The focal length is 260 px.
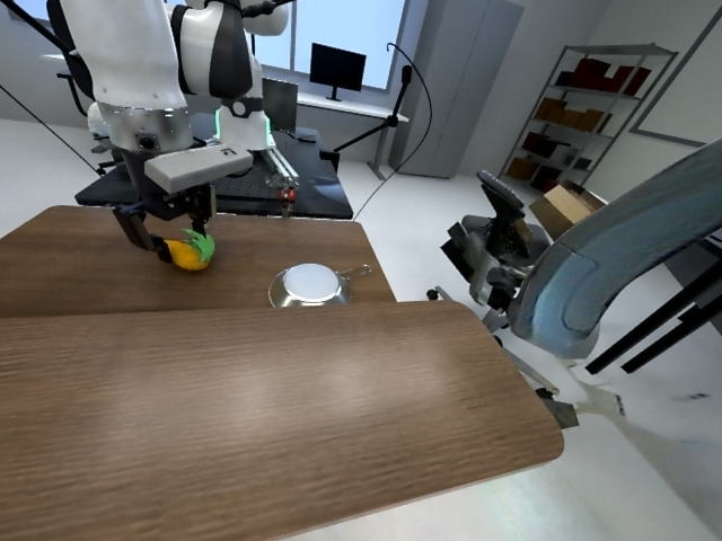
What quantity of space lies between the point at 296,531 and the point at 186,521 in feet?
0.17

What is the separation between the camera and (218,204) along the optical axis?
57.7 centimetres

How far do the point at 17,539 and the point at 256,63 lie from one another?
87.0cm

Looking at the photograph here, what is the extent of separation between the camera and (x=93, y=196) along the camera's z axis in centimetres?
50.3

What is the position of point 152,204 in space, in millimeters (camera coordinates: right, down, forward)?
(-285, -91, 331)

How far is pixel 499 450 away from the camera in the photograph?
0.600ft

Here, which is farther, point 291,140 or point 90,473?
point 291,140

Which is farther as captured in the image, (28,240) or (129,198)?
(129,198)

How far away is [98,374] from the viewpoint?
0.16m

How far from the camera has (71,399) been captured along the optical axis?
0.15 metres

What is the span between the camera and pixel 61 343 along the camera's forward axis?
171mm

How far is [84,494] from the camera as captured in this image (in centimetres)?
12.5

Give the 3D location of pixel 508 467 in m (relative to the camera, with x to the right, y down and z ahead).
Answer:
(0.091, 0.122, 0.176)

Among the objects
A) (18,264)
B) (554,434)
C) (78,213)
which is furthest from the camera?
(78,213)

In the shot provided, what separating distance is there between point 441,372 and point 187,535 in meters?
0.18

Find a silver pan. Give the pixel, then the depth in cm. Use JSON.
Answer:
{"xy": [302, 291], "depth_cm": 39.8}

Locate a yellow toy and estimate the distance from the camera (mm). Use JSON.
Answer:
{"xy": [190, 257], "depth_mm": 391}

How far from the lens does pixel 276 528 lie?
132 mm

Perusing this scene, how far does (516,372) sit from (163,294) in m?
0.45
